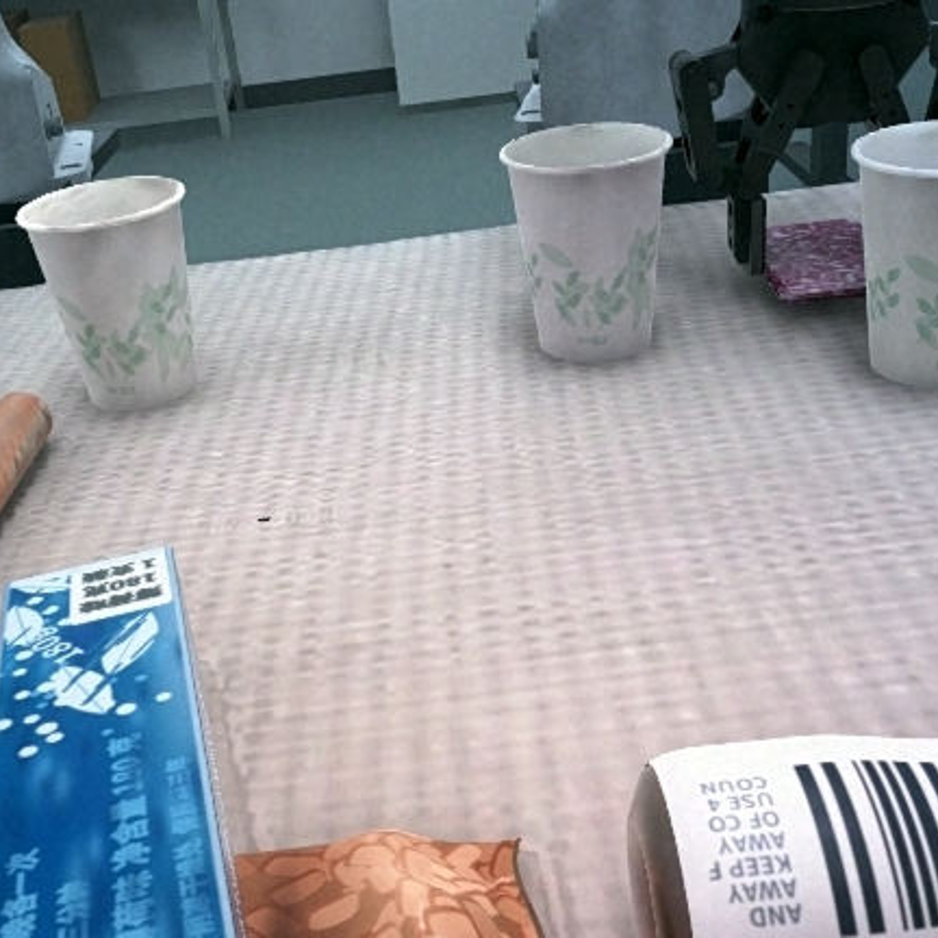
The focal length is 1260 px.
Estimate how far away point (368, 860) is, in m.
0.279
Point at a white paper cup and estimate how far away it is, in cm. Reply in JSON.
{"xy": [921, 255], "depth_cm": 46.5}
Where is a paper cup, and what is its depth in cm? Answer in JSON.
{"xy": [609, 176], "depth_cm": 50.5}
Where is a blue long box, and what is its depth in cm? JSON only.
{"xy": [118, 708], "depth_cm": 28.8}
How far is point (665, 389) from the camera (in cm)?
52.1
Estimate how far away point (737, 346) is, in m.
0.551
